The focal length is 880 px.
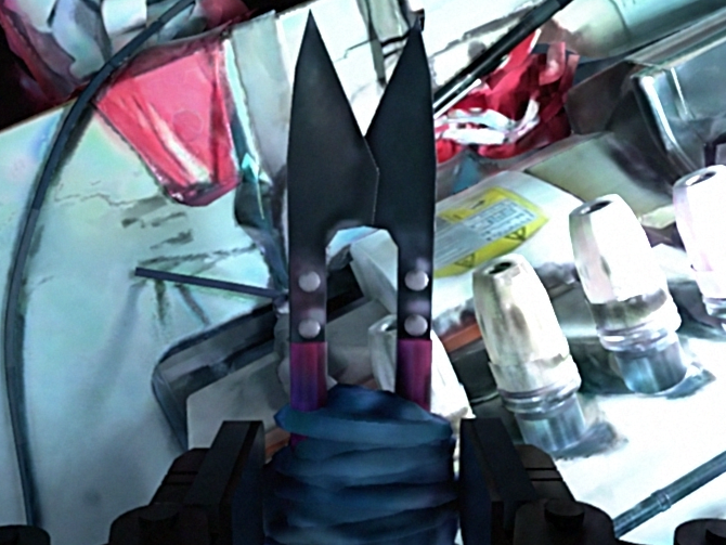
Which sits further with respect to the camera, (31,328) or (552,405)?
(31,328)

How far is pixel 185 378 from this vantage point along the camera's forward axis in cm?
44.2

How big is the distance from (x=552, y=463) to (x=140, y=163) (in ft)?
0.932

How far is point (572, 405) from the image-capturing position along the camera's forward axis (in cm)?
22.8

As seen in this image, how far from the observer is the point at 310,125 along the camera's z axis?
147mm

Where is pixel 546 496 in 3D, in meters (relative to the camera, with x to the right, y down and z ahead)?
(0.027, 0.033, 0.129)

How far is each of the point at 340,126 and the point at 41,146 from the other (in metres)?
0.264

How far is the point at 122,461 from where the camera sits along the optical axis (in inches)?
15.80

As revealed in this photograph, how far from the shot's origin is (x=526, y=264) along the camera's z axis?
0.721 ft

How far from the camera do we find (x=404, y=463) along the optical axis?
0.485 ft

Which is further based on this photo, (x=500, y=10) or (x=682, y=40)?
(x=500, y=10)

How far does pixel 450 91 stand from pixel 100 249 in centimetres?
17.0

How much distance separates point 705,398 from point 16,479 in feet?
0.994

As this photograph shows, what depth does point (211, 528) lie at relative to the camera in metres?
0.119

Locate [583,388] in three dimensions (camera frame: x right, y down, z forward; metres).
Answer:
(0.061, 0.032, 0.245)

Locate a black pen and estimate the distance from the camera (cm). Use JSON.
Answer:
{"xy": [455, 93], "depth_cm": 39.4}

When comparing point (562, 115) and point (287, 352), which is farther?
point (562, 115)

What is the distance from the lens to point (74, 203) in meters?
0.380
